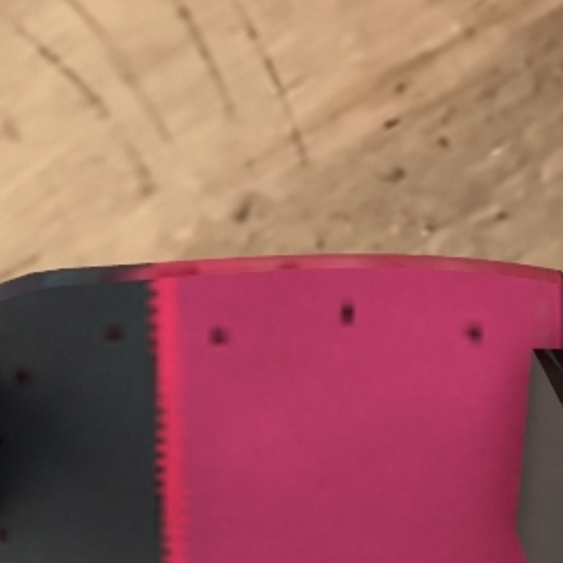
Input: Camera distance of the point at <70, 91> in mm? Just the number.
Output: 215
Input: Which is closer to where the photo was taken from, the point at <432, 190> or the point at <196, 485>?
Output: point at <196, 485>
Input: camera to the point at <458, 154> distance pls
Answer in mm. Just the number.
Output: 227
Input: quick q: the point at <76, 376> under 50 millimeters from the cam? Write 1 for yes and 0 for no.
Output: 0
